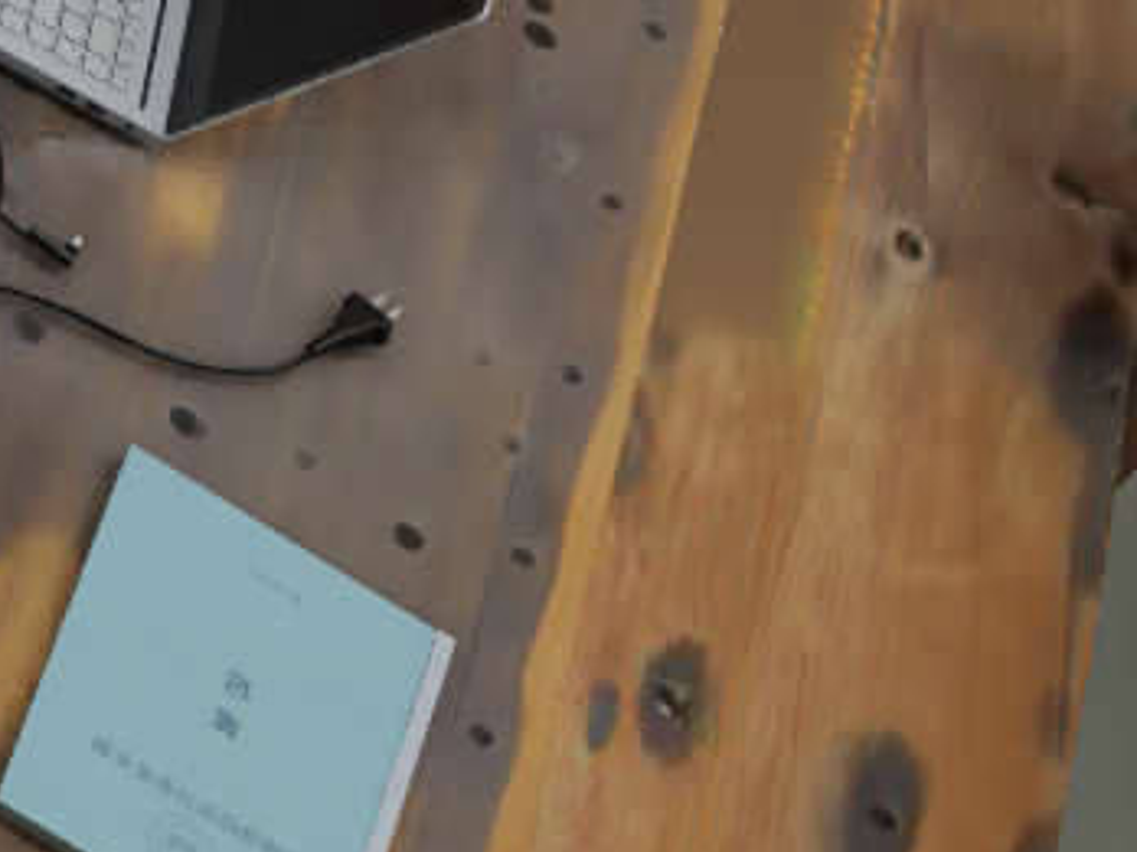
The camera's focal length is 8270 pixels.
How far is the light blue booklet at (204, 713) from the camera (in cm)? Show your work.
True span ≈ 21.3 cm
Opposite edges: (58, 625), (394, 828)
Apparent span = √((394 - 58)² + (828 - 625)²) = 393 px
Distance = focal length · true span / apparent span = 8270 · 21.3 / 393 = 448.2 cm
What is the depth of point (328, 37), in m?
4.63
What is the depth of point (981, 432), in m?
5.44
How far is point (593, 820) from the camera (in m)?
5.02
